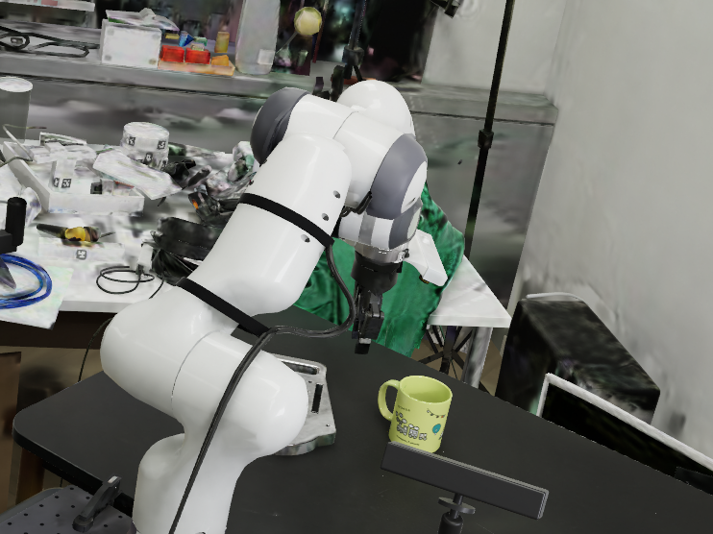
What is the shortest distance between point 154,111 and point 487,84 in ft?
3.250

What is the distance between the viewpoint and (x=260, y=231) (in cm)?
150.7

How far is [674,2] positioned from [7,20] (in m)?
1.787

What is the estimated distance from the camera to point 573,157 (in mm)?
3881

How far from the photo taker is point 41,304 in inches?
97.72

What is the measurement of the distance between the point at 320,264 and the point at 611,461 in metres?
0.676

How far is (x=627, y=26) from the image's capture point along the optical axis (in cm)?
362.6

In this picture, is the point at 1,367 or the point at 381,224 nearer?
the point at 381,224

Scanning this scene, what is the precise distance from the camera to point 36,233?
2.738 meters

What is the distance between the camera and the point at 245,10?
3628 millimetres

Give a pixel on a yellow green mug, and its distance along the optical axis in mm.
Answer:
[416,428], 2185 mm

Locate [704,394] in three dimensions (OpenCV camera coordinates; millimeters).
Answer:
(799, 292, 3214)

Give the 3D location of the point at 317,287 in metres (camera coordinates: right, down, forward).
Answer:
(-0.074, 0.039, 2.627)

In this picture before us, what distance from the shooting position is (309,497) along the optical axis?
2.045m

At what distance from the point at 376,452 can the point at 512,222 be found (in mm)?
2015

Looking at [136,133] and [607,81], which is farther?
[607,81]

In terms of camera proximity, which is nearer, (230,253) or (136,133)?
(230,253)

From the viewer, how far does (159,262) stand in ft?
8.714
